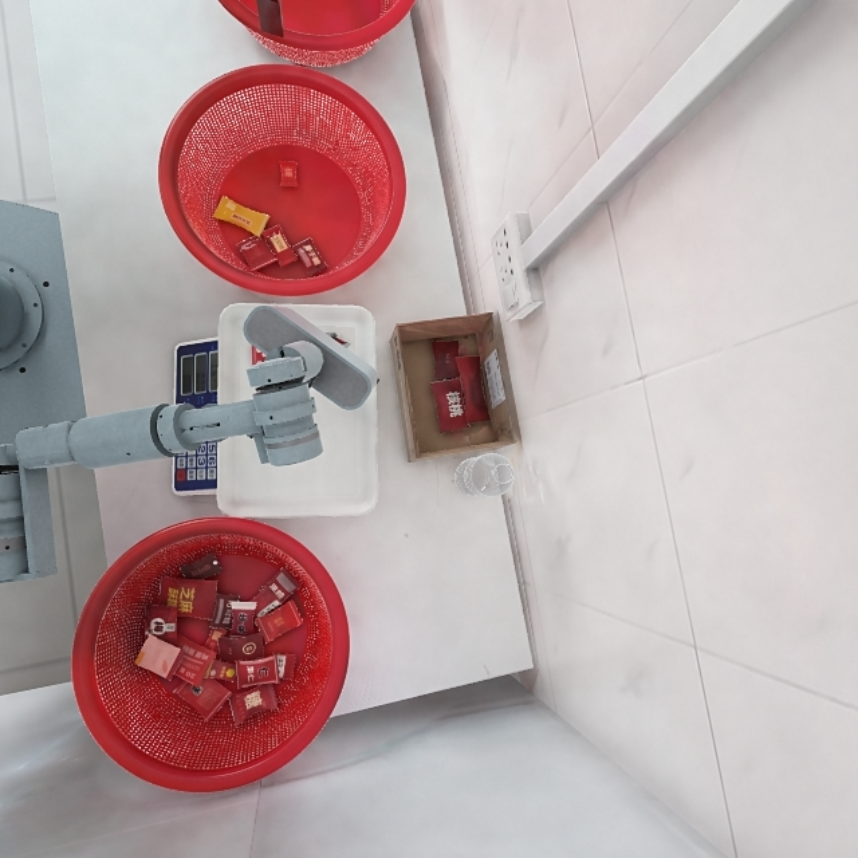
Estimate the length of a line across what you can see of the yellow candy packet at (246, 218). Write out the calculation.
Real size: about 7.6 cm
Endpoints: (218, 206), (264, 226)
Size in the image = sqrt((264 - 218)^2 + (226 - 206)^2) = 50 px
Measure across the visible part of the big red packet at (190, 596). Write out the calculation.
Real size: about 7.9 cm
Endpoints: (159, 593), (215, 599)
Size in the image = sqrt((215 - 159)^2 + (599 - 593)^2) = 56 px
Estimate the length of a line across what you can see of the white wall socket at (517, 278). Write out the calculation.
Real size: about 13.1 cm
Endpoints: (506, 214), (525, 316)
Size in the image = sqrt((525 - 506)^2 + (316 - 214)^2) = 104 px
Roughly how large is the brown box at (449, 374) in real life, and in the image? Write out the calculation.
Real size: about 20.8 cm
Endpoints: (441, 319), (462, 454)
Size in the image = sqrt((462 - 441)^2 + (454 - 319)^2) = 137 px
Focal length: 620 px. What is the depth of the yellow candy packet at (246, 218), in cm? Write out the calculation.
Depth = focal length * real size / size in the image = 620 * 7.6 / 50 = 94.2 cm
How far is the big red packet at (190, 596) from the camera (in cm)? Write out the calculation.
Depth = focal length * real size / size in the image = 620 * 7.9 / 56 = 87.5 cm
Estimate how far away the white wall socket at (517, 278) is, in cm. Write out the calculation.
Depth = focal length * real size / size in the image = 620 * 13.1 / 104 = 78.1 cm
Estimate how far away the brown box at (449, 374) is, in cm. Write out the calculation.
Depth = focal length * real size / size in the image = 620 * 20.8 / 137 = 94.1 cm
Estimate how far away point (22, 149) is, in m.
1.675
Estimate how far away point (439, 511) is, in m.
1.005
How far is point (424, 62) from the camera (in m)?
1.128
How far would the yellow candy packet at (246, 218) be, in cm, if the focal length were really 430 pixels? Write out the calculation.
Depth = focal length * real size / size in the image = 430 * 7.6 / 50 = 65.4 cm
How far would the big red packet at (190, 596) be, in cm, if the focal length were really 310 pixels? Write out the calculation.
Depth = focal length * real size / size in the image = 310 * 7.9 / 56 = 43.7 cm
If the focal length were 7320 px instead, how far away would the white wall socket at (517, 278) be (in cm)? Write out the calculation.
Depth = focal length * real size / size in the image = 7320 * 13.1 / 104 = 922.0 cm
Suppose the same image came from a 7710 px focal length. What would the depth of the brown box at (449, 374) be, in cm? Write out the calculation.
Depth = focal length * real size / size in the image = 7710 * 20.8 / 137 = 1170.6 cm
